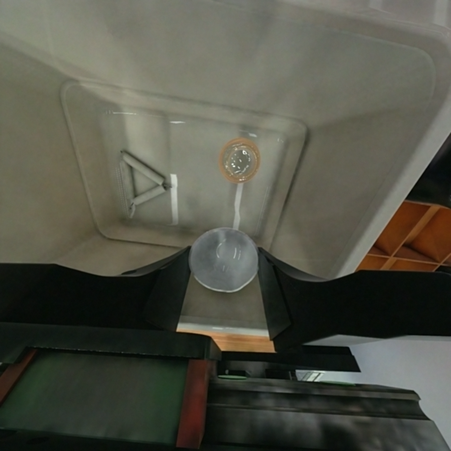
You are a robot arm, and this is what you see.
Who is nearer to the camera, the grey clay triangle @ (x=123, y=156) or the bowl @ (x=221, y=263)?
the bowl
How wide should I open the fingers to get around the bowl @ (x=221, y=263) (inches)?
2.5 in
